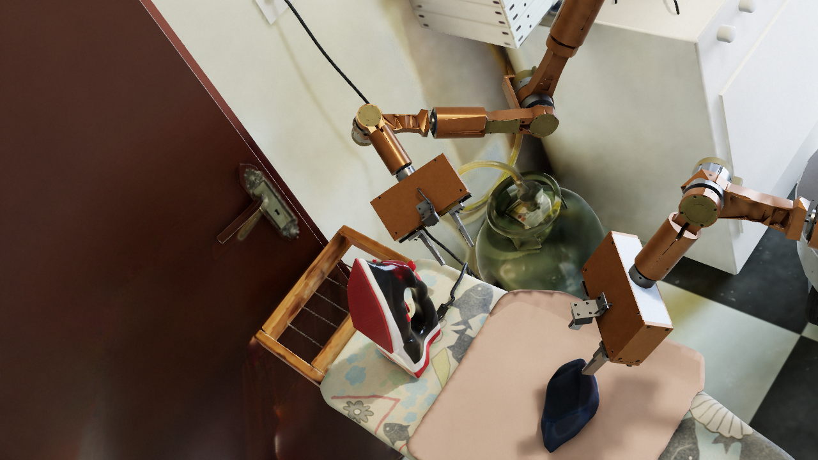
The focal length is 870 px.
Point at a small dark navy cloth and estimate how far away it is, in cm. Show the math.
Position in the image: (565, 416)
Edges: (564, 443), (579, 358)
Apparent size = √((579 - 564)² + (443 - 358)²) = 86 px
Real size ≈ 13.1 cm
Depth = focal length × real size / apparent size = 870 × 13.1 / 86 = 132.5 cm
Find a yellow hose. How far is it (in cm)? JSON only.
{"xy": [509, 169], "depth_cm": 203.2}
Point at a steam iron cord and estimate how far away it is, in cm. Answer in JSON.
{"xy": [312, 36], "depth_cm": 166.7}
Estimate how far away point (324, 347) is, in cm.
163.1
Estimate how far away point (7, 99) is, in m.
1.266
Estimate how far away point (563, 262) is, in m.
2.120
